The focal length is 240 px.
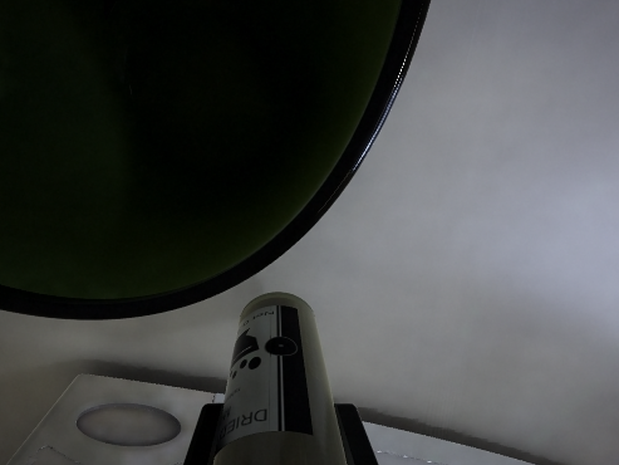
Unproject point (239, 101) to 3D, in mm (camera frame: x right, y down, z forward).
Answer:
(-36, -63, 113)

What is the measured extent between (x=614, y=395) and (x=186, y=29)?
0.429 m

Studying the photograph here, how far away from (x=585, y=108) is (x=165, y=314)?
0.276 metres

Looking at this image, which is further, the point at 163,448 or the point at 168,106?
the point at 163,448

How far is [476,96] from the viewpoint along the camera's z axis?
14.0cm

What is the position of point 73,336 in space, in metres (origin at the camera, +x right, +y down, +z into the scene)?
(-0.180, 0.078, 0.155)

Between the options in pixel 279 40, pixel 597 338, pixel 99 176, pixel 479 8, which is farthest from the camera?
pixel 597 338

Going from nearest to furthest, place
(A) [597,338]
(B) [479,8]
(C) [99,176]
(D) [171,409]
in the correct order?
(C) [99,176], (B) [479,8], (D) [171,409], (A) [597,338]

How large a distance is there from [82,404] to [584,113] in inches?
13.31

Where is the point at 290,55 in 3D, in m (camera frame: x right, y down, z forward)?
(-0.010, -0.076, 0.105)

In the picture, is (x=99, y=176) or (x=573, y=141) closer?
(x=99, y=176)

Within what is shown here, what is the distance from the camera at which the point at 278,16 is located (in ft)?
0.320

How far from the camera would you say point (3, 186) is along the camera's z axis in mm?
48

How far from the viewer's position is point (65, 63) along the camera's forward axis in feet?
0.248

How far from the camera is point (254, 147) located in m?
0.121

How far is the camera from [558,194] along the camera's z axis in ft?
0.560

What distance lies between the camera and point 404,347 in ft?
0.675

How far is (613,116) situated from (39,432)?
0.362 m

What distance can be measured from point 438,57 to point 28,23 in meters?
0.163

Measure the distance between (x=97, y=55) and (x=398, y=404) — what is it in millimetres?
314

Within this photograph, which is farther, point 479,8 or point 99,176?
point 479,8

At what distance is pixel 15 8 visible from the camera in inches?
2.29

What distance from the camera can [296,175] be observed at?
0.095 meters
